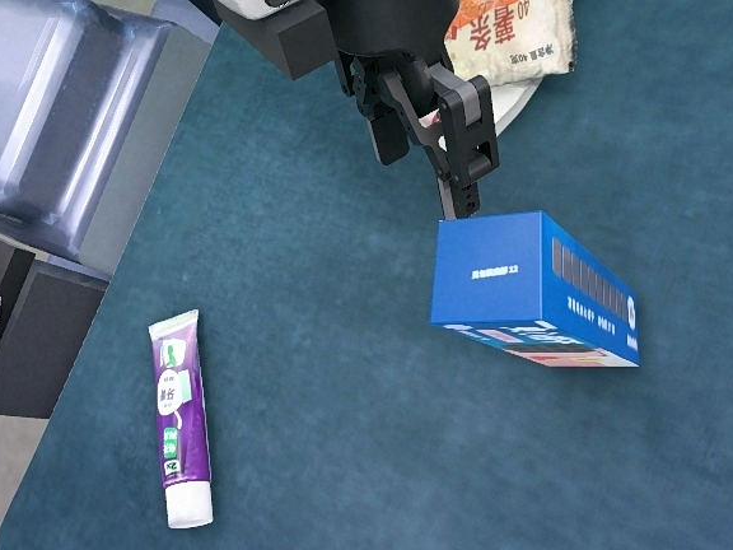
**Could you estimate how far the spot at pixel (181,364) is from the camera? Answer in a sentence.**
The spot at pixel (181,364) sits 644 mm from the camera.

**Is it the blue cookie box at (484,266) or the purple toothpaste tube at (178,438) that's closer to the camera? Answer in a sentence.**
Between the purple toothpaste tube at (178,438) and the blue cookie box at (484,266), the nearer to the camera turns out to be the blue cookie box.

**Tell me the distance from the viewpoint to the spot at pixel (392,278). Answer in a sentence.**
The z-distance from the camera to the spot at pixel (392,278) is 608 mm.

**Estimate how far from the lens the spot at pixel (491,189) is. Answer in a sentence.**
The distance from the camera to the spot at pixel (491,189) is 592 mm.

